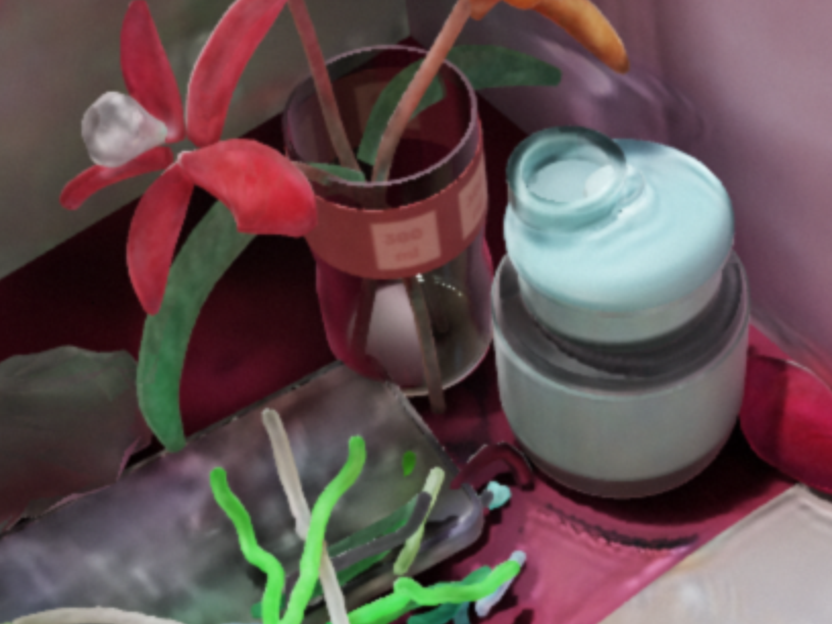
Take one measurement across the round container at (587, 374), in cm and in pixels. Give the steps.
Real size ≈ 7.7 cm
Edge pixels: (498, 376), (746, 372)
Apparent size = √((746 − 498)² + (376 − 372)²) = 248 px
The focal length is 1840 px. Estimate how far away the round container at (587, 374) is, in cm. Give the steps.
Distance = focal length × real size / apparent size = 1840 × 7.7 / 248 = 57.1 cm
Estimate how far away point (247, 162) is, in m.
0.474
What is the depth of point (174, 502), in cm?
60.2
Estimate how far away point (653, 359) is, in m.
0.546
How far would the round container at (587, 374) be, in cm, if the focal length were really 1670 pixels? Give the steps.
Distance = focal length × real size / apparent size = 1670 × 7.7 / 248 = 51.9 cm
